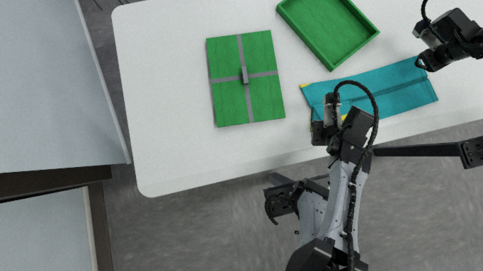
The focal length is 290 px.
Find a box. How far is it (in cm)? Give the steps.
Location: (309, 3)
Opposite edges: (303, 40), (349, 0)
Span in pixels = √((349 - 303)² + (40 - 0)²) = 61 px
True span ≈ 21.0 cm
Distance from the camera = focal length · true span / span in pixels = 290 · 21.0 / 61 = 99.8 cm
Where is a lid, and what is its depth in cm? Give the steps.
Location: (253, 88)
Opposite edges: (238, 33), (251, 123)
Span in pixels = √((251 - 238)² + (123 - 33)²) = 91 px
True span ≈ 29.9 cm
Distance from the camera = focal length · true span / span in pixels = 290 · 29.9 / 91 = 95.3 cm
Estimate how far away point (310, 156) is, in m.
0.925
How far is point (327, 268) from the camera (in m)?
0.509
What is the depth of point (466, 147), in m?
0.898
